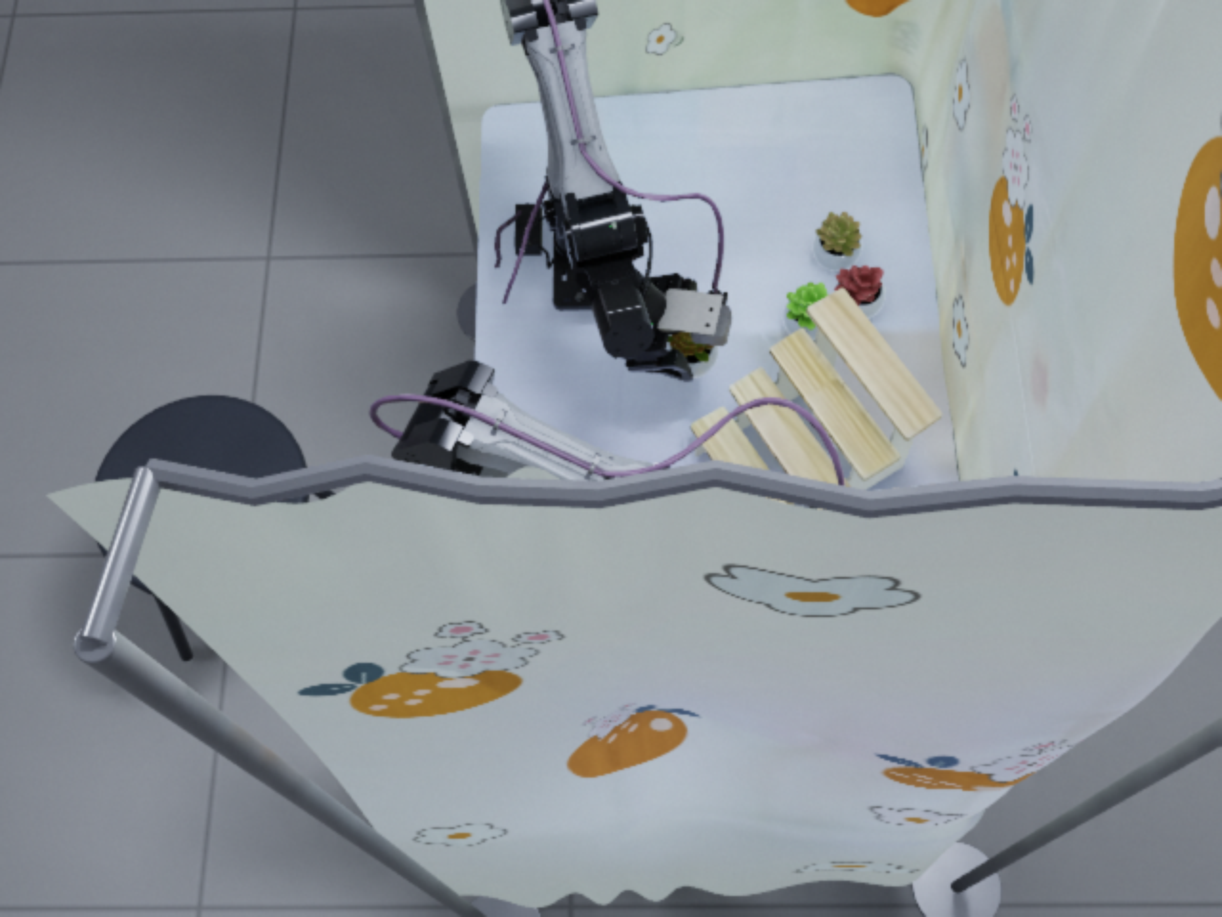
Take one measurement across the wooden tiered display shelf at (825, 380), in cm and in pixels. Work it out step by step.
Actual size ≈ 20.6 cm
Edges: (782, 338), (905, 458)
Apparent size = sqrt((905 - 782)^2 + (458 - 338)^2) = 172 px
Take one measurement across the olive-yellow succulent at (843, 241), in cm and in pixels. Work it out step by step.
Actual size ≈ 6.3 cm
Edges: (813, 241), (862, 241)
Apparent size = 862 - 813 = 49 px
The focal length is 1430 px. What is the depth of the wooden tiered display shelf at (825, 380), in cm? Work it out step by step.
Depth = focal length * actual size / apparent size = 1430 * 20.6 / 172 = 171.3 cm
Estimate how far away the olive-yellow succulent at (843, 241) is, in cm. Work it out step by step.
Depth = focal length * actual size / apparent size = 1430 * 6.3 / 49 = 183.9 cm
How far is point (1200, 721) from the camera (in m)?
2.364
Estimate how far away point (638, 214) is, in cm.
152.9
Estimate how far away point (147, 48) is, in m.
2.979
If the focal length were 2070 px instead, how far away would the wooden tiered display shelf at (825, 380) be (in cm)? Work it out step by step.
Depth = focal length * actual size / apparent size = 2070 * 20.6 / 172 = 247.9 cm
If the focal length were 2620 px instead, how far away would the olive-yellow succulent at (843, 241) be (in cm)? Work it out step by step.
Depth = focal length * actual size / apparent size = 2620 * 6.3 / 49 = 336.9 cm
